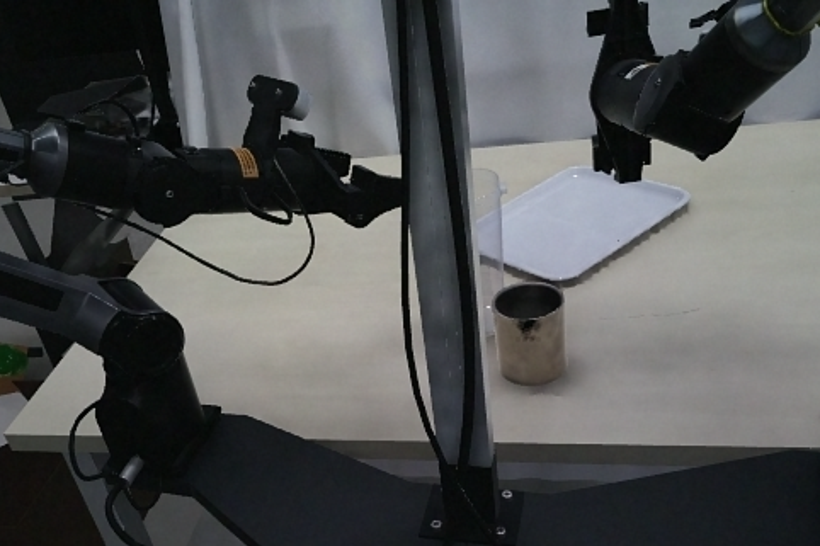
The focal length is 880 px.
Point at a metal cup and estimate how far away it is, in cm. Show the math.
Pixel: (538, 307)
Endpoints: (527, 282), (532, 385)
Span in pixels = √((532 - 527)² + (385 - 282)²) = 103 px
Actual span ≈ 10.5 cm
Distance from the camera = focal length · actual span / span in pixels = 880 · 10.5 / 103 = 89.7 cm
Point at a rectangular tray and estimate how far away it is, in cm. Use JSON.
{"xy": [572, 227], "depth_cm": 111.9}
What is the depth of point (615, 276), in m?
1.011
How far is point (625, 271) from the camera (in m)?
1.016
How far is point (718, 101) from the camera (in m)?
0.602
